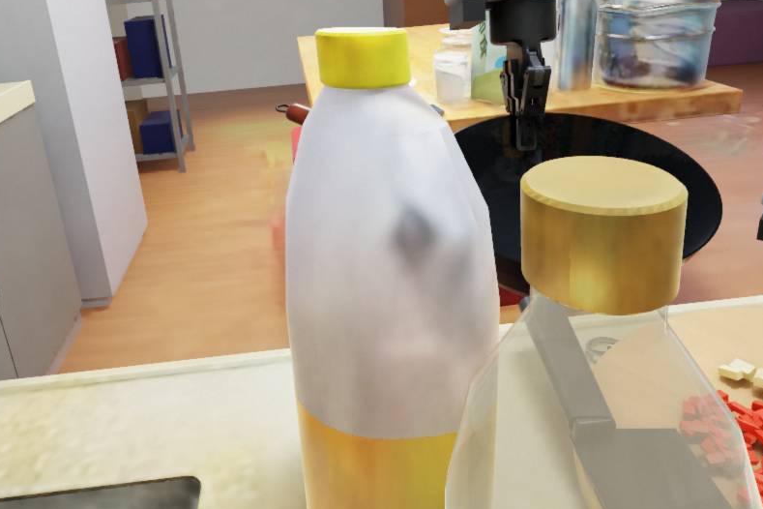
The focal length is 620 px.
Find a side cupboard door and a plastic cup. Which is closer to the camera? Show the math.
Side cupboard door: pixel (25, 281), depth ≈ 163.2 cm
Plastic cup: pixel (449, 74), depth ≈ 142.9 cm
Comparison: 142.9 < 163.2
Answer: plastic cup
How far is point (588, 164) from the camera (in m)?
0.149
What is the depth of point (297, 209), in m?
0.224
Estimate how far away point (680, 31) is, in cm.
133.4
